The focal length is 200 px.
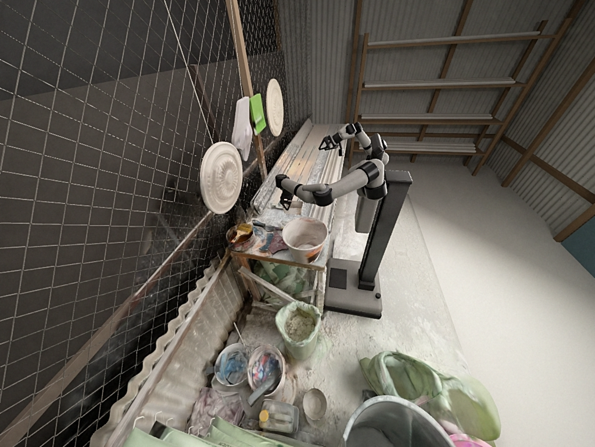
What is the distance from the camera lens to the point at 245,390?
139.8 centimetres

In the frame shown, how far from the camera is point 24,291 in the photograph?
0.652m

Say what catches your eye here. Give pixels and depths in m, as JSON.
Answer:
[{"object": "white plastic mixing bucket", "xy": [312, 233], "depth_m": 1.244}, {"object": "light green bag", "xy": [406, 380], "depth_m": 1.219}, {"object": "white round ceiling medallion", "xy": [226, 183], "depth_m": 1.129}, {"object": "plaster medallion", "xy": [273, 85], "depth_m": 1.627}]

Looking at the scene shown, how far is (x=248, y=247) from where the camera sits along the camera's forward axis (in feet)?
4.232

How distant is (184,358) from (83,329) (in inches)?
20.72

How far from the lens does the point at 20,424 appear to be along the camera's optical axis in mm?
671

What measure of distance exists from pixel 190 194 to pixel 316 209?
875 millimetres

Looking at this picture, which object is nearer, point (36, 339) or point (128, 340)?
point (36, 339)

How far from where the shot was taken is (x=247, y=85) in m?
1.261

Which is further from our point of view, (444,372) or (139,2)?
(444,372)

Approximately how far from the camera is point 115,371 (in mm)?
979

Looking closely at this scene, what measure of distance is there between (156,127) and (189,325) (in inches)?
40.63

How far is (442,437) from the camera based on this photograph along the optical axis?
2.707 ft

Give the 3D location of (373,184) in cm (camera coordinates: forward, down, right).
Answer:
(90.1, -17.7, 34.4)

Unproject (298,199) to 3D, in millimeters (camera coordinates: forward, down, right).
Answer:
(1640, -198, 12)

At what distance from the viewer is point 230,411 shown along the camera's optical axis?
122.8 cm

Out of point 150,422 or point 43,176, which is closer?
point 43,176

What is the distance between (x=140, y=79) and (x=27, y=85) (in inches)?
14.14
